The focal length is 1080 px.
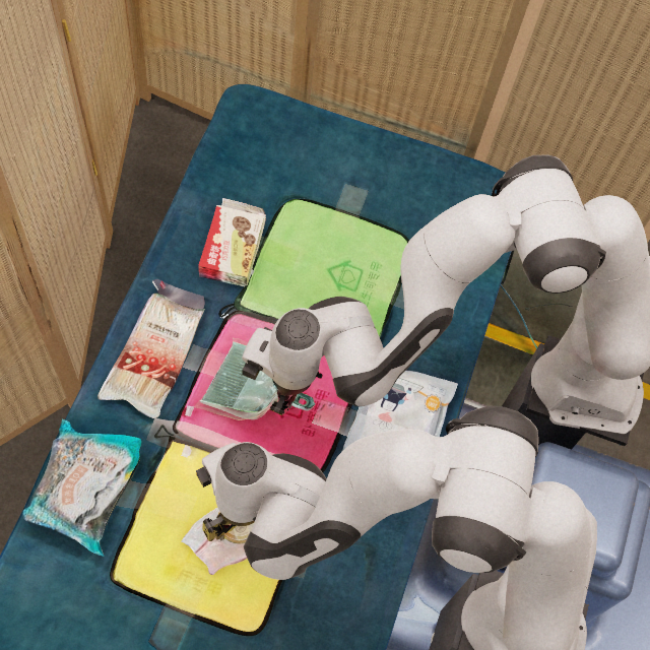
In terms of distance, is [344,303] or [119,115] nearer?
[344,303]

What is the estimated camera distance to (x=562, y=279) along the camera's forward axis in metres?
1.53

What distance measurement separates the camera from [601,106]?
2.48 metres

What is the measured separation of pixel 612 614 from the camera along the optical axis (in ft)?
7.60

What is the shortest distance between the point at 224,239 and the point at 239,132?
301 mm

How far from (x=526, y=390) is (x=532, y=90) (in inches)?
30.97

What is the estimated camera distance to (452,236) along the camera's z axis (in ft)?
5.14

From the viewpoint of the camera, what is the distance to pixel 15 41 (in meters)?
1.89

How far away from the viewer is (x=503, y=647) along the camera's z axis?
5.969 feet

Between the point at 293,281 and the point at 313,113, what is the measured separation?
43.2cm

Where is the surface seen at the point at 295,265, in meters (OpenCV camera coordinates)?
(-0.062, -0.122, 2.219)

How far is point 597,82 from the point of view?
2.42 meters

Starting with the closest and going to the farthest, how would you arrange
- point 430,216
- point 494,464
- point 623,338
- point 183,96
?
point 494,464 < point 623,338 < point 430,216 < point 183,96

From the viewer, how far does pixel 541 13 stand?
91.37 inches

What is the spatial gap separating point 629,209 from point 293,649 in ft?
3.09

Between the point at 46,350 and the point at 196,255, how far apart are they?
478 mm

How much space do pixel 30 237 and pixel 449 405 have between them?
2.903ft

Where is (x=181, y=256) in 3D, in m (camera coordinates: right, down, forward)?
(-0.295, -0.141, 2.212)

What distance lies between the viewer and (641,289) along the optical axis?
171.1 centimetres

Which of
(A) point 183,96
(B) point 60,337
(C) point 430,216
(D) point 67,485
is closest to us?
(D) point 67,485

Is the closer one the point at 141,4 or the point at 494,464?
the point at 494,464

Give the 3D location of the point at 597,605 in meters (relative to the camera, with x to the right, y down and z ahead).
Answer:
(0.534, 0.550, 2.109)

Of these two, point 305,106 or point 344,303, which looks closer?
point 344,303
